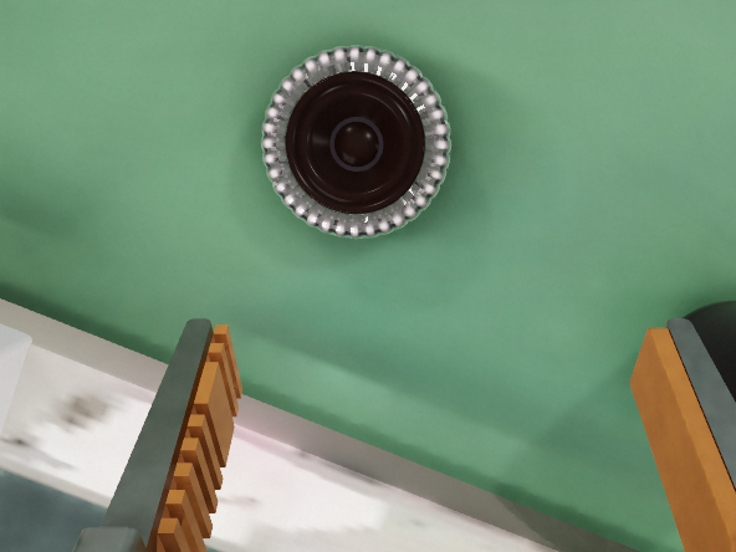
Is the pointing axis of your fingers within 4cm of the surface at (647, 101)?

nope

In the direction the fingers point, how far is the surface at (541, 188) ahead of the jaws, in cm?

approximately 12.4cm

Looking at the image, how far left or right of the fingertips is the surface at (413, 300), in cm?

0.1cm to the left

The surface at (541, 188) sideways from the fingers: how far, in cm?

4.4cm to the right

